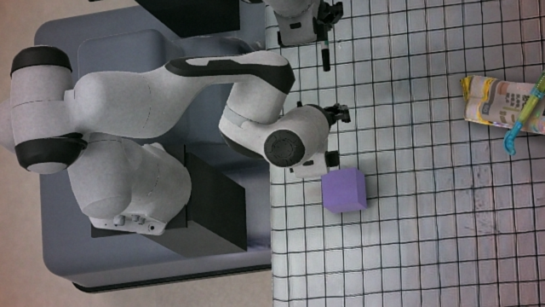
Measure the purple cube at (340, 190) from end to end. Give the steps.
Real size ≈ 8.8 cm
Endpoints: (322, 193), (365, 187)
Apparent size = √((365 - 322)² + (193 - 187)²) = 43 px
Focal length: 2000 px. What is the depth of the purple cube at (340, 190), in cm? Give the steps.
Depth = focal length × real size / apparent size = 2000 × 8.8 / 43 = 409.3 cm
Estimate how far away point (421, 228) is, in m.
3.834
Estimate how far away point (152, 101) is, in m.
3.373
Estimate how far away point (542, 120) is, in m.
3.763
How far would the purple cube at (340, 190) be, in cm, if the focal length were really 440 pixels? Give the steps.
Depth = focal length × real size / apparent size = 440 × 8.8 / 43 = 90.0 cm
